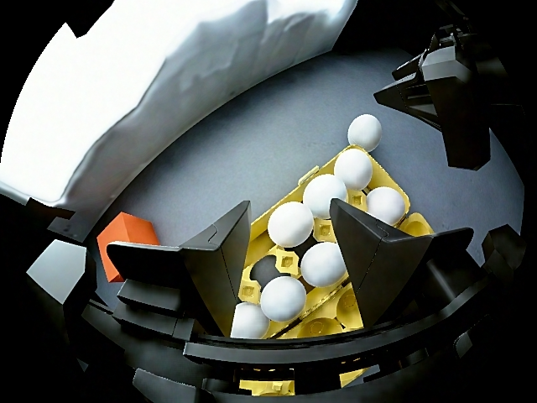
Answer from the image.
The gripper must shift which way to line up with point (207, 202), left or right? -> left
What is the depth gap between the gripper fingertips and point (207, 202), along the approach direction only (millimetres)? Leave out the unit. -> 91
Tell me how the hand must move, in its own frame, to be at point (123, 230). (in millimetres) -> left 168, down 46, forward 24
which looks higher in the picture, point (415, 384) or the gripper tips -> the gripper tips
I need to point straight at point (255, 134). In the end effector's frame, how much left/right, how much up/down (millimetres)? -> left 32, up 20
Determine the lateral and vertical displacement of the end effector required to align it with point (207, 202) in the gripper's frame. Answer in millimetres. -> left 87, down 48
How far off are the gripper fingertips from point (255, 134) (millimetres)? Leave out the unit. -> 158
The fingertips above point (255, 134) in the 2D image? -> no
